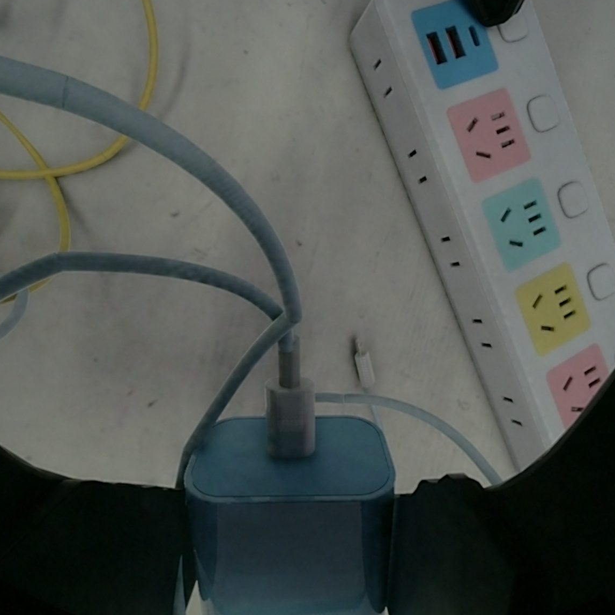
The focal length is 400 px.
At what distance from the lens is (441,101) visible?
168mm

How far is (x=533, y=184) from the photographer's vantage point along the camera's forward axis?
0.180 m

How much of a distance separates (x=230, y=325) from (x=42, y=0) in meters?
0.151

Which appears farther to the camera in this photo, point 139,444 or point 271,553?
point 139,444

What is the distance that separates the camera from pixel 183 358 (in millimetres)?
172

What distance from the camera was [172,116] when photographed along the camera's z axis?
0.557 feet

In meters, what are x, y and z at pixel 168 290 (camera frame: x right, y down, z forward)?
(-0.060, -0.008, 0.170)

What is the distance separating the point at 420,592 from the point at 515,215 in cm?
16.0

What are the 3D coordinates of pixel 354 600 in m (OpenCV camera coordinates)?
(0.009, 0.059, 0.081)

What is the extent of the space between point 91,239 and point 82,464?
9.2 cm

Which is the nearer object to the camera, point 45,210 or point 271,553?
point 271,553

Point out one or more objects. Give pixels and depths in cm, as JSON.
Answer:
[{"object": "blue cable", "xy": [120, 118], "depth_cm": 3.8}, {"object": "blue plug", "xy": [256, 506], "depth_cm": 7.3}]

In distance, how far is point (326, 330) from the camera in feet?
0.619

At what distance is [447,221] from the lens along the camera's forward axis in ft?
0.587

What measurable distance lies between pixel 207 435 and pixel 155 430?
92 mm

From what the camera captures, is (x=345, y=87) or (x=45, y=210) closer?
(x=45, y=210)

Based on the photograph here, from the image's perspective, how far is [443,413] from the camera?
8.08 inches

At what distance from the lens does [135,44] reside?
165 millimetres
